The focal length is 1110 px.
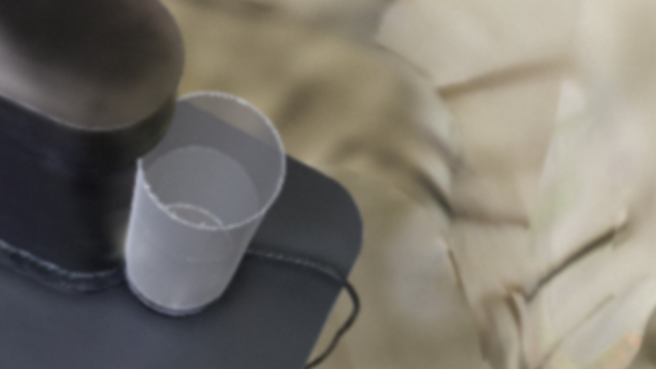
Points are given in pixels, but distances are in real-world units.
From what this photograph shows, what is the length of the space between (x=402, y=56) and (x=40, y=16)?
575 mm

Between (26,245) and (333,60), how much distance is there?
51.9 cm

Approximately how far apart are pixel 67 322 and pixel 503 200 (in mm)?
530

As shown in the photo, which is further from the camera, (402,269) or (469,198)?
(402,269)

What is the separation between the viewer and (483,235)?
144.7 centimetres

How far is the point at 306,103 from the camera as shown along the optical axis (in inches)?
57.43

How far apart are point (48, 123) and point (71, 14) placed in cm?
6.8

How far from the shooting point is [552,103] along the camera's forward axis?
953 millimetres

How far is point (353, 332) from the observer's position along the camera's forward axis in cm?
169.0

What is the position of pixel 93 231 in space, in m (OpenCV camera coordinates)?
(-0.166, 0.034, 0.774)

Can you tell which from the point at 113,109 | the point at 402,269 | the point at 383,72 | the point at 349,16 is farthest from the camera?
the point at 402,269

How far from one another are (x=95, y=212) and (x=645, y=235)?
0.38 meters

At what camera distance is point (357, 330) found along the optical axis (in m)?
1.69

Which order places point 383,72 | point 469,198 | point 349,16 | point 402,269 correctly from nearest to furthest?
point 349,16, point 383,72, point 469,198, point 402,269

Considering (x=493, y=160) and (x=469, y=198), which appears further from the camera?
(x=469, y=198)

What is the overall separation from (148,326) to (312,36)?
1.433 feet

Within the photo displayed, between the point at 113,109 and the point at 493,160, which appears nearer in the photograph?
the point at 113,109

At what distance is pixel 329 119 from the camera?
59.78 inches

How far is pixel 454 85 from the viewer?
1113 millimetres

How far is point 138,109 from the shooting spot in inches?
24.60

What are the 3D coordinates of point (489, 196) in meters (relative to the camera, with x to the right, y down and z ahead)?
(0.183, 0.013, 1.270)

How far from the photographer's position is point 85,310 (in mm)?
872

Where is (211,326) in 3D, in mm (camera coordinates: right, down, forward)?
(-94, 114, 890)
